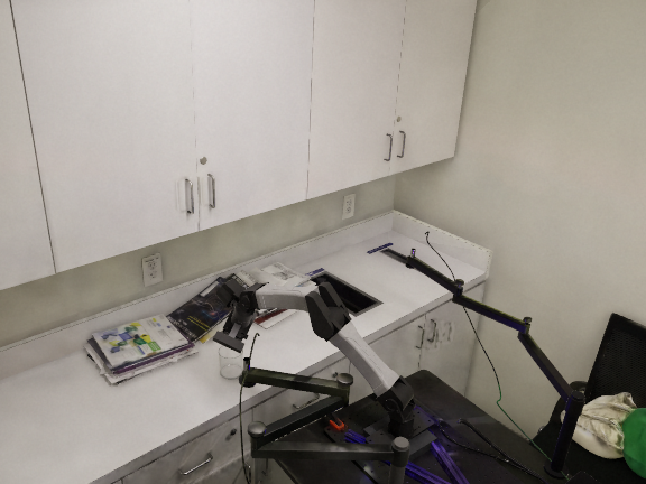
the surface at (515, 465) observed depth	1.6 m
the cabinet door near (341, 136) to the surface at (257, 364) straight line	0.9 m
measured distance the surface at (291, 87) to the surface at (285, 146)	0.2 m
